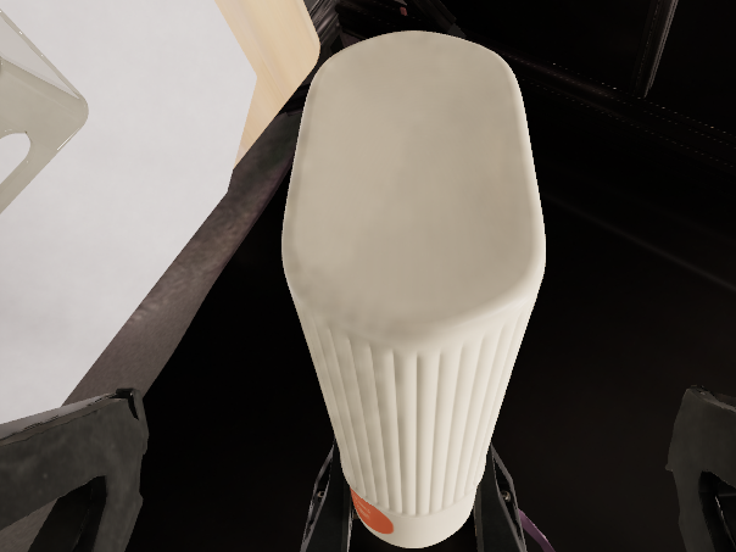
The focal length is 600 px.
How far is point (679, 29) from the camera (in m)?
1.450
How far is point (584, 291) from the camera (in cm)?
138.1
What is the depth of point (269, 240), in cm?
159.0
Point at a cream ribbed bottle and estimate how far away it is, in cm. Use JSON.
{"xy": [417, 311], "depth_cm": 11.4}
